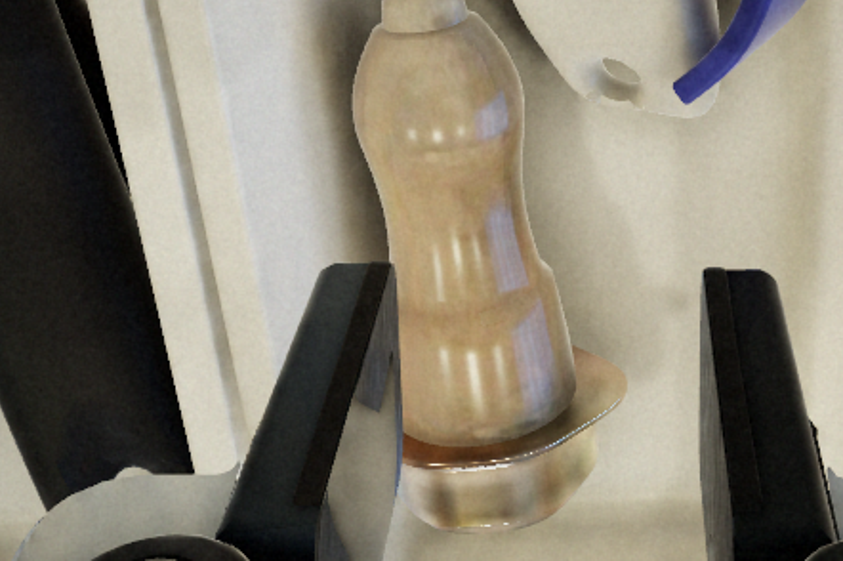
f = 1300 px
gripper tip distance to the point at x=29, y=327: 101 millimeters.
sideways offset of the point at x=61, y=166 from fingertips: Left by 69 millimeters.
the point at x=61, y=166 depth: 177 millimeters.
